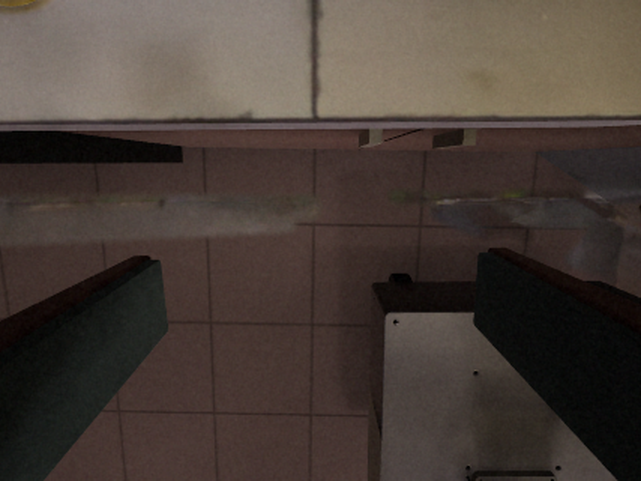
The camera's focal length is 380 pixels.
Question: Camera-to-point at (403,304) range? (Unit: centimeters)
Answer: Around 78.6 cm.

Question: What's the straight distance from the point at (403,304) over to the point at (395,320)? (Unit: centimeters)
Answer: Estimated: 4.3 cm.

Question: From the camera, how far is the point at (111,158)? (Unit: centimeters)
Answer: 67.6 cm or so.

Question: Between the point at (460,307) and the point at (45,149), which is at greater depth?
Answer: The more distant is the point at (460,307).

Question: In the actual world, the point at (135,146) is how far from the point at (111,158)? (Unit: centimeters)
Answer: That's roughly 9.9 cm.

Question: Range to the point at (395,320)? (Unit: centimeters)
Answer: I'd estimate 76.1 cm.

